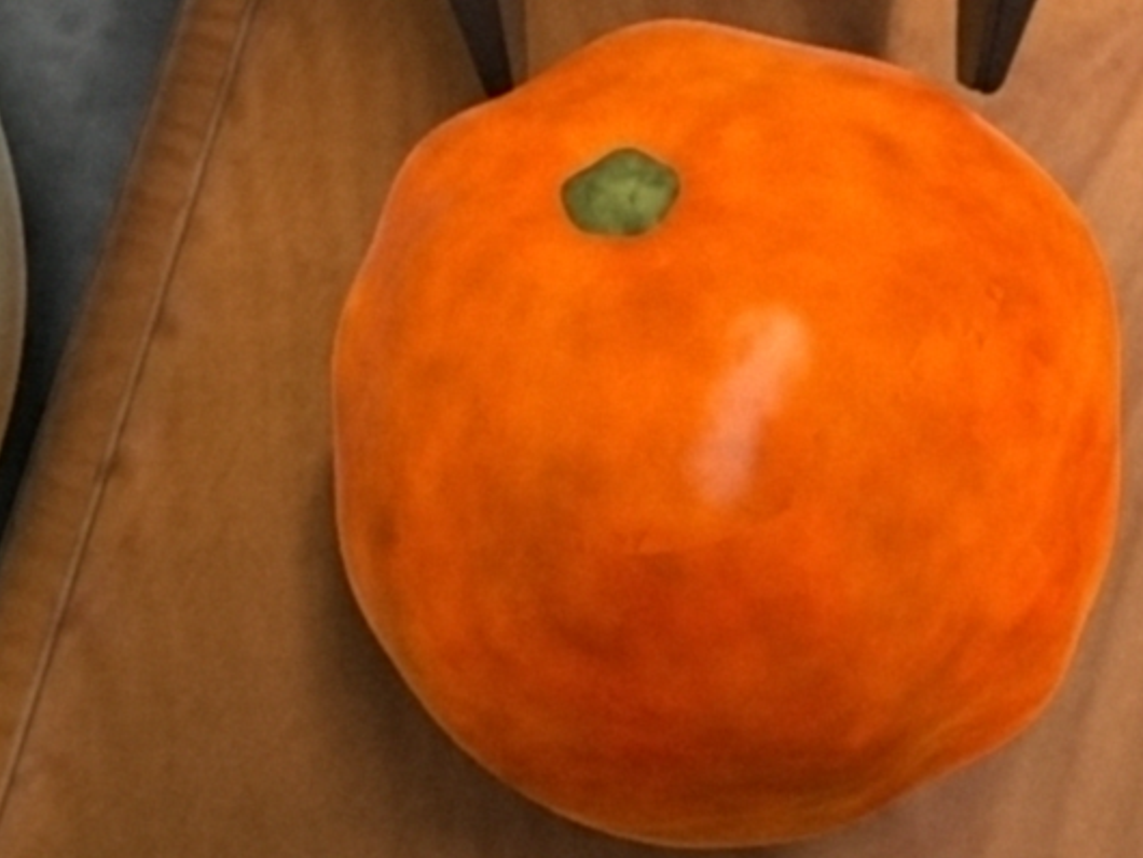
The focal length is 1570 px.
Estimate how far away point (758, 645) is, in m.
0.116
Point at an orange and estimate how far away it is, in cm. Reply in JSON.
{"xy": [839, 320], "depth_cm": 11.6}
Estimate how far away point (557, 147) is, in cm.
12.8
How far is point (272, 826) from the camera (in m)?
0.181
